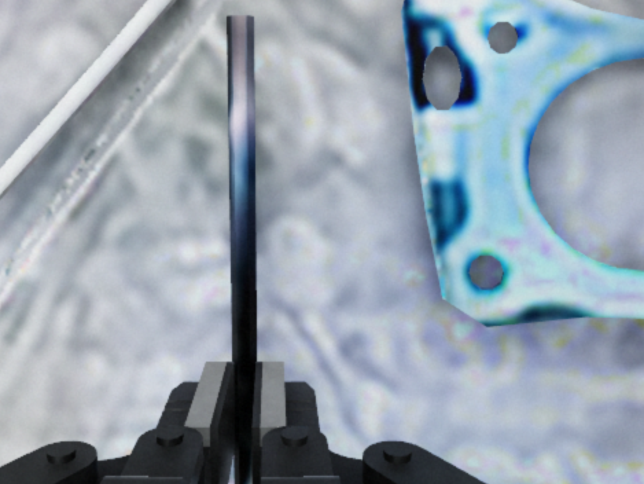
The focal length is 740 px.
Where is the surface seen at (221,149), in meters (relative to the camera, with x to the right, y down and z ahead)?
(-0.027, -0.025, 0.198)

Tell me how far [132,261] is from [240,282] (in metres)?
0.05

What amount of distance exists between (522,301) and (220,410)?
79 millimetres

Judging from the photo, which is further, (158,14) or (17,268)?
(17,268)

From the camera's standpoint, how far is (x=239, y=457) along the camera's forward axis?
0.18 m

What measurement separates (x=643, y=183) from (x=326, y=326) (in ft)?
0.29

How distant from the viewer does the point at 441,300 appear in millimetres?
196

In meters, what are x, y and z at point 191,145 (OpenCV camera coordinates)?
(-0.036, -0.026, 0.199)

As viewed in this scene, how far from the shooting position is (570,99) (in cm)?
18.1

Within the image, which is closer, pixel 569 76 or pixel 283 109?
pixel 569 76

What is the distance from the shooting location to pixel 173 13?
0.631 feet

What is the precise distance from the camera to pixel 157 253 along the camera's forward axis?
207mm

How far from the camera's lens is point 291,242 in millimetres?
200

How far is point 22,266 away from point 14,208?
17mm

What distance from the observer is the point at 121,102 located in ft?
0.66

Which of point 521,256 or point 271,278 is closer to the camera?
point 521,256

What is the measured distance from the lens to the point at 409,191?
19.2 cm
